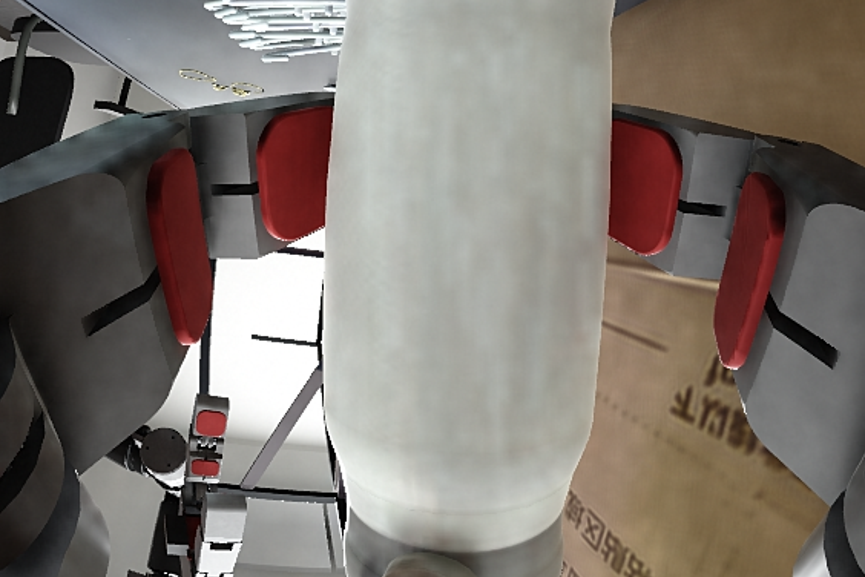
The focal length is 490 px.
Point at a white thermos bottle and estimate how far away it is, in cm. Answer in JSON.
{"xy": [477, 323], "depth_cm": 8.5}
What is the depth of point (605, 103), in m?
0.100
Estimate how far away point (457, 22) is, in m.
0.084
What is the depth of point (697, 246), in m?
0.107
